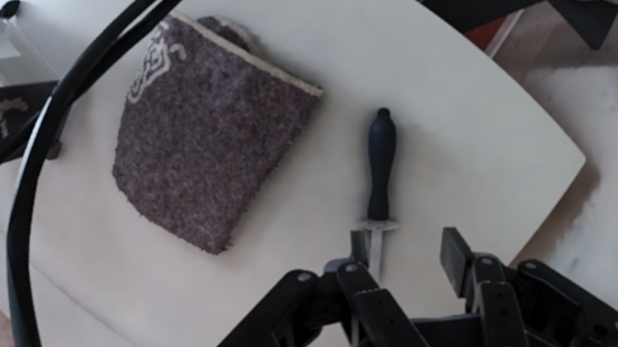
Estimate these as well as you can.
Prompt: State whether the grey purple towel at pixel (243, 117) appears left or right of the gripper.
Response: left

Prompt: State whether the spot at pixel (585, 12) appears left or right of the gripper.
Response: right

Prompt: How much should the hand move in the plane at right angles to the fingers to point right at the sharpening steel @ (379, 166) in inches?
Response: 0.1 to the left; 0.7 up

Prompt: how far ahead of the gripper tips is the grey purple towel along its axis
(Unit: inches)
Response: 3.7

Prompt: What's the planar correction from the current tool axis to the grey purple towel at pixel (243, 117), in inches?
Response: 4.3 to the left; 2.4 up

